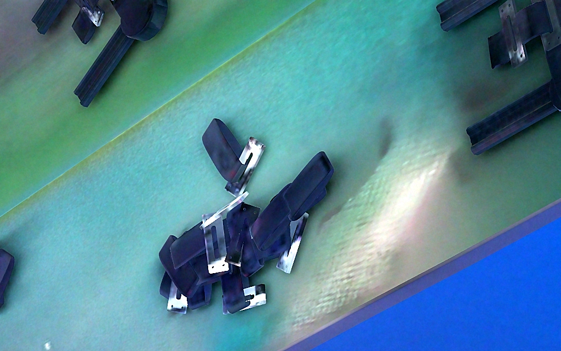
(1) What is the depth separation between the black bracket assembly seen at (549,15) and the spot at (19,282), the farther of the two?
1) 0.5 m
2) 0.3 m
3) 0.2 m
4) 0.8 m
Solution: 1
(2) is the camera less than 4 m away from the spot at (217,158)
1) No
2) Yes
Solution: 2
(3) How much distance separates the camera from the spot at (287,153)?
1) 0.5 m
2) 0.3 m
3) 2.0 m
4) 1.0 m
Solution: 3
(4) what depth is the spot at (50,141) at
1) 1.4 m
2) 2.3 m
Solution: 2
